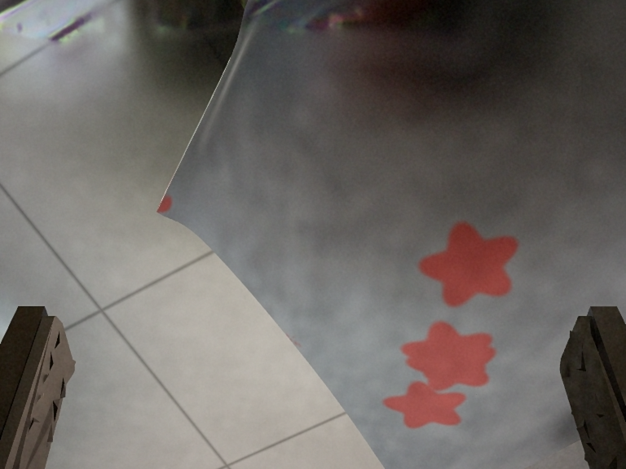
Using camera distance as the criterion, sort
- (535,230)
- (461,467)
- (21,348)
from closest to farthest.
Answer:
(21,348) → (535,230) → (461,467)

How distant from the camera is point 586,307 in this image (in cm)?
42.1

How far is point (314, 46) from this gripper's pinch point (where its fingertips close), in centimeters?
25.9

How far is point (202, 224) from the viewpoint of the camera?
42.2 cm

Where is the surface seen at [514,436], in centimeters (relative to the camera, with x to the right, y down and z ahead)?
(13.5, 13.5, 50.1)

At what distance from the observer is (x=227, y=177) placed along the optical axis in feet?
1.322

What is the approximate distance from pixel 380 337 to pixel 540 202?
0.123 meters

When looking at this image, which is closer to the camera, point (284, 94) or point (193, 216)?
point (284, 94)

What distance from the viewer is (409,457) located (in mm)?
520

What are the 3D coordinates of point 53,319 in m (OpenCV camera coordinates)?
(-0.042, 0.014, 0.122)

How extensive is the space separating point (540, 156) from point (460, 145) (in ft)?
0.131

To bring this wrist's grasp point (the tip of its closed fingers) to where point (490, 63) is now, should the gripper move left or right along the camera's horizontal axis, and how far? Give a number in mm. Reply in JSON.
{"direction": "right", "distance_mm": 83}

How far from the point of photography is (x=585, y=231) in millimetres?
392

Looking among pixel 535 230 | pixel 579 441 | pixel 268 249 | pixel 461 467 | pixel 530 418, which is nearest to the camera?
pixel 535 230

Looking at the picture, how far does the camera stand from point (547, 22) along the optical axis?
357 millimetres

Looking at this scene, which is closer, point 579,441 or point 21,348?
point 21,348

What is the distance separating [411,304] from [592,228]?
0.104 m

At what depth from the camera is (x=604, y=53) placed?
14.17 inches

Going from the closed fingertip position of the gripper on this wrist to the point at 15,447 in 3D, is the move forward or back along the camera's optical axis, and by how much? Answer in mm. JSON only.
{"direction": "back", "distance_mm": 22}

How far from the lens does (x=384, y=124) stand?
1.213 feet

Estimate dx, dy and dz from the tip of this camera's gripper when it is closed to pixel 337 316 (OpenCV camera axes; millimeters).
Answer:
(14, 30, 310)

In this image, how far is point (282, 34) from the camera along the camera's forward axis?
14.39 inches

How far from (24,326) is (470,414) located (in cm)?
40.1

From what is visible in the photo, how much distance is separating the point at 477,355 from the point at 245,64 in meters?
0.211

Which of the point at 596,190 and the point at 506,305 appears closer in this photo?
the point at 596,190

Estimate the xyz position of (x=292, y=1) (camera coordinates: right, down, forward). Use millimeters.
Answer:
(-10, -114, 365)

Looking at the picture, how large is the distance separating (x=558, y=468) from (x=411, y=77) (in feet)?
1.912
